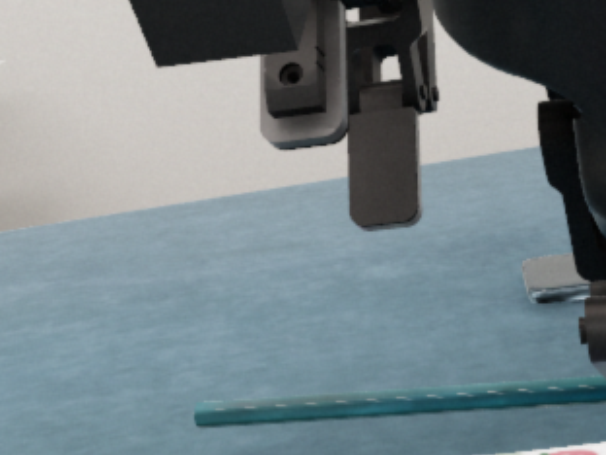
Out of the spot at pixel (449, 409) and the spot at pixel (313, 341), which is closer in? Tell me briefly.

The spot at pixel (449, 409) is in front.

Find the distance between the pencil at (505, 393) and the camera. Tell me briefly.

Roughly 334 mm from the viewpoint.

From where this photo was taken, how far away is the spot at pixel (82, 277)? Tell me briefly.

The spot at pixel (82, 277) sits about 945 mm away.

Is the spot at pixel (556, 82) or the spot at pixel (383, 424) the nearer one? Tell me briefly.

The spot at pixel (556, 82) is nearer.

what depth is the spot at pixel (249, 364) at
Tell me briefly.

I'd say 689 mm.

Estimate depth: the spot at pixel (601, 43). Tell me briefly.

I'd estimate 213 mm.

